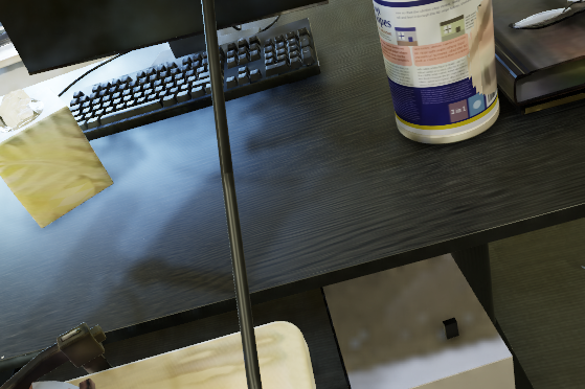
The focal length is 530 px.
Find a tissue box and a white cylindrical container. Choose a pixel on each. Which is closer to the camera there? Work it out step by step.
Tissue box: pixel (32, 153), depth ≈ 65.5 cm
White cylindrical container: pixel (446, 63), depth ≈ 50.3 cm
Comparison: 50.3 < 65.5
Closer to the camera: white cylindrical container
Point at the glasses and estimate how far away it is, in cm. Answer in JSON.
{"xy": [549, 15], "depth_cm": 55.9}
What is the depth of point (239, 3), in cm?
78.3
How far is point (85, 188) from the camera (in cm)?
70.9
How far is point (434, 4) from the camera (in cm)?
47.0
